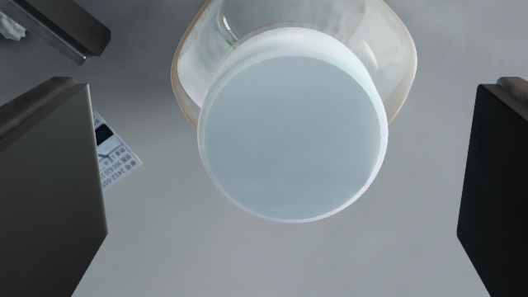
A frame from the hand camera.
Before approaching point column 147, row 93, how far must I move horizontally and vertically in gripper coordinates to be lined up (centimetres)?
left: 7.4 cm / down: 4.6 cm
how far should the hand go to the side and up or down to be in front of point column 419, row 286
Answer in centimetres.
right: 8.6 cm / down: 16.9 cm
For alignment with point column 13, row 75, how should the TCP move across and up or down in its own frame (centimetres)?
left: 14.7 cm / down: 3.7 cm
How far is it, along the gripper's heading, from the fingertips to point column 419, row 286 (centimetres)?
about 19.8 cm
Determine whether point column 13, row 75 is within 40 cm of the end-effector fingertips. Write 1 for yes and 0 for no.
1
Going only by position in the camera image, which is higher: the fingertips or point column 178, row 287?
the fingertips
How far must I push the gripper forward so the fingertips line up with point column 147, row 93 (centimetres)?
about 19.8 cm
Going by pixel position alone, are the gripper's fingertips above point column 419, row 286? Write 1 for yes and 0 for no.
1
